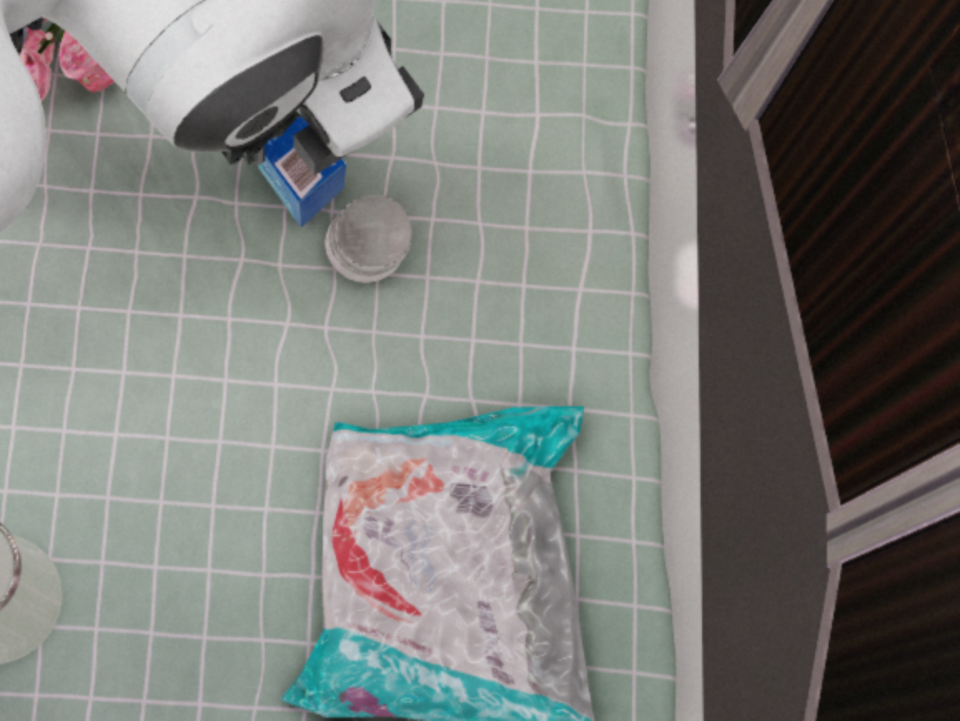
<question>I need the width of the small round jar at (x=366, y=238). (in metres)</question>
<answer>0.06</answer>
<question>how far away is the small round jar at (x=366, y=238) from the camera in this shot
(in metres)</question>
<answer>1.50</answer>
